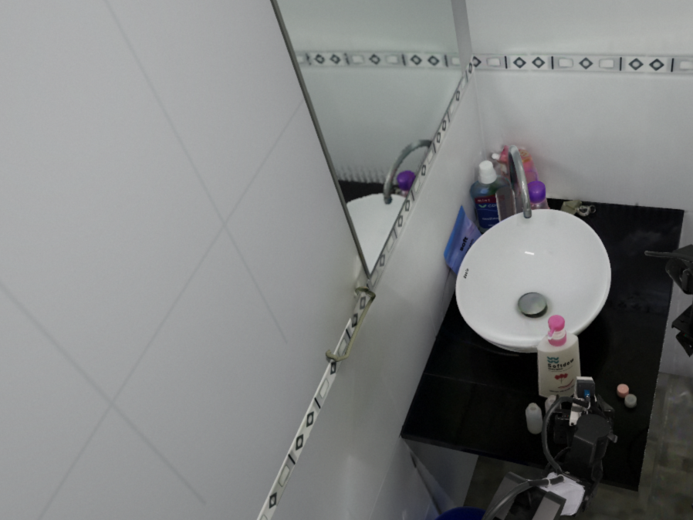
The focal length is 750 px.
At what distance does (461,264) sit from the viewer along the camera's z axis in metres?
1.760

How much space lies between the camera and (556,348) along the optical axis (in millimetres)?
1473

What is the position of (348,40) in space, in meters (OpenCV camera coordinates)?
(0.003, -0.339, 1.169)

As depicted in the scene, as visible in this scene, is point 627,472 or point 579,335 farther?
point 579,335

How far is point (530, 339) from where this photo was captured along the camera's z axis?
1.601 meters

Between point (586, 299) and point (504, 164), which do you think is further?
point (504, 164)

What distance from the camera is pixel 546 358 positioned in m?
1.496

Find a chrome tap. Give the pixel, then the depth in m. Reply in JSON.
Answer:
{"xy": [514, 171], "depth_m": 1.844}

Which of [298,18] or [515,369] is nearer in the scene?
[298,18]

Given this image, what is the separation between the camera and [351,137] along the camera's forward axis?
122.2cm

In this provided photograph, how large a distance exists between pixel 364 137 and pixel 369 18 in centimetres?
19.0

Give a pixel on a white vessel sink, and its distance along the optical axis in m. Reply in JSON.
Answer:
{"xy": [566, 282], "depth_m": 1.763}

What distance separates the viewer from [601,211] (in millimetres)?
1936

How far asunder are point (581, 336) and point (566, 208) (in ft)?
1.327

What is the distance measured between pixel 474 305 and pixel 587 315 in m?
0.254

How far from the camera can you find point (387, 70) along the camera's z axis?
131.9cm

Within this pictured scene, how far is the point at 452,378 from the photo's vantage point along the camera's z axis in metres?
1.710

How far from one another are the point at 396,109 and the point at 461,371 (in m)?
0.657

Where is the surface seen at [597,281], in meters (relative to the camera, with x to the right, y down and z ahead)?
(0.574, 0.050, 1.692)
